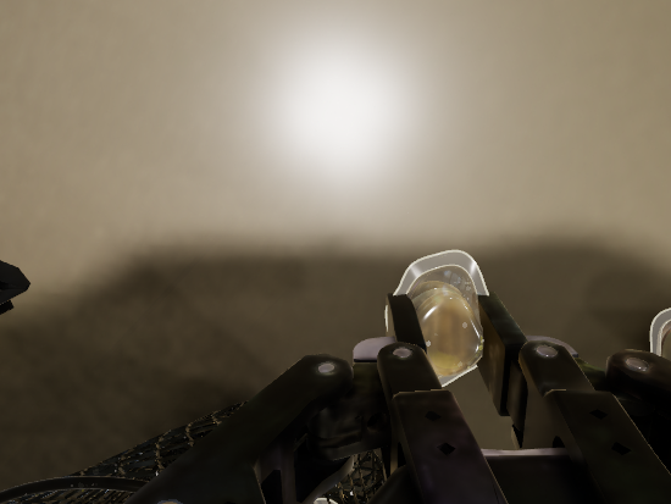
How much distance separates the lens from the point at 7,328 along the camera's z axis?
255mm

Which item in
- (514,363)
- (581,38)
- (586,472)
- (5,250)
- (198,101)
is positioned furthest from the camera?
(5,250)

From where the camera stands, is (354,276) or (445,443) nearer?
(445,443)

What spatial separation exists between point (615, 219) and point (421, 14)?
0.117 metres

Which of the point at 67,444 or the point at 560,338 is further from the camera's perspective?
the point at 67,444

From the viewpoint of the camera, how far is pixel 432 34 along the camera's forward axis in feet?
0.689

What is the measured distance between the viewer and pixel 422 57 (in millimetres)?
212

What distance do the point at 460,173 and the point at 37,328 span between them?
0.216 meters

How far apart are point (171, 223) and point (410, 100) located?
0.122 metres

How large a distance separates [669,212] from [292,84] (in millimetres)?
166

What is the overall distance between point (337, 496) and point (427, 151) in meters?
0.160

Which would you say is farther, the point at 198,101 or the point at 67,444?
the point at 67,444

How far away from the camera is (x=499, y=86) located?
0.208 metres

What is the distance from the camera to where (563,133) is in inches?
8.13

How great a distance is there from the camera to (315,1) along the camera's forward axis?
0.707 feet

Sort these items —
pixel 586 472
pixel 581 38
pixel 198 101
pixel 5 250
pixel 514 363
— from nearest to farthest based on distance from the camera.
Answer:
1. pixel 586 472
2. pixel 514 363
3. pixel 581 38
4. pixel 198 101
5. pixel 5 250

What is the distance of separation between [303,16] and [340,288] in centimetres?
12.0

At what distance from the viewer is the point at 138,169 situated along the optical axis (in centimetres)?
23.6

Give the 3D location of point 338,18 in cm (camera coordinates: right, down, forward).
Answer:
(0.1, -10.0, 21.5)

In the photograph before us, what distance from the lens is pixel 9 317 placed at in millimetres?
255

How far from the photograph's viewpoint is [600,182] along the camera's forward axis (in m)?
0.206

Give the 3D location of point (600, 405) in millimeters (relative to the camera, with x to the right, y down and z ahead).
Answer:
(50, 29, 95)

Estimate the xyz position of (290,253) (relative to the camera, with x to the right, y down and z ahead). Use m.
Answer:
(-0.020, 0.000, 0.229)
